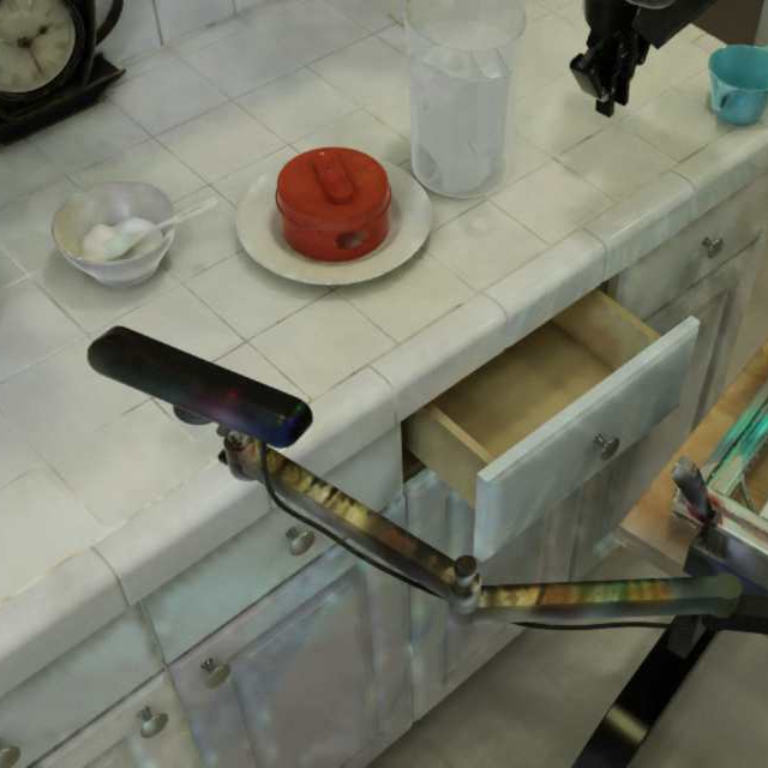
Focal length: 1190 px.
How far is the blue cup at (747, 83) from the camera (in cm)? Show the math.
Real size ≈ 10.4 cm
Edge pixels: (746, 45), (749, 125)
Size in pixels = √((749 - 746)² + (125 - 45)²) = 80 px
Distance = focal length × real size / size in pixels = 1190 × 10.4 / 80 = 154.7 cm
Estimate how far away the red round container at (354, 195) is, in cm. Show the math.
Real size ≈ 11.8 cm
Edge pixels: (277, 204), (390, 204)
Size in pixels = 390 - 277 = 113 px
Distance = focal length × real size / size in pixels = 1190 × 11.8 / 113 = 124.3 cm
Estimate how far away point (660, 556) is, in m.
1.230
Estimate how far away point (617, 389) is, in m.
1.299
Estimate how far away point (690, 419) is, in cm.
193.1
